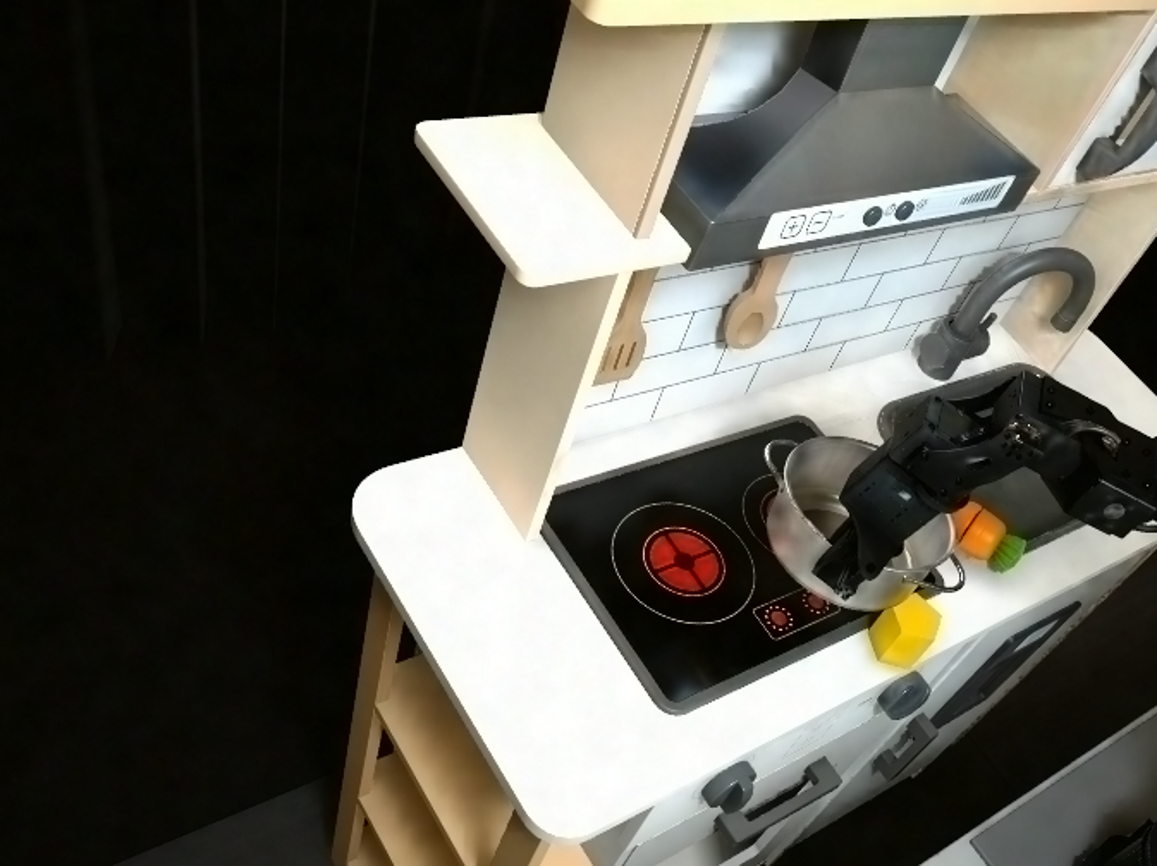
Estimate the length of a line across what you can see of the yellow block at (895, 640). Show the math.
Actual size: about 5.4 cm
Opposite edges: (878, 661), (928, 603)
Apparent size = sqrt((928 - 878)^2 + (661 - 603)^2) = 77 px
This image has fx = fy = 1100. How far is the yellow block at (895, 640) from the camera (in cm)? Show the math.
Depth = focal length * actual size / apparent size = 1100 * 5.4 / 77 = 77.1 cm
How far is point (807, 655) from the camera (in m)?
0.773
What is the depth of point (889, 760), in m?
1.088
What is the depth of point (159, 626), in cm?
122.8
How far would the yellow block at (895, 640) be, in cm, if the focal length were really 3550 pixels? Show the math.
Depth = focal length * actual size / apparent size = 3550 * 5.4 / 77 = 249.0 cm
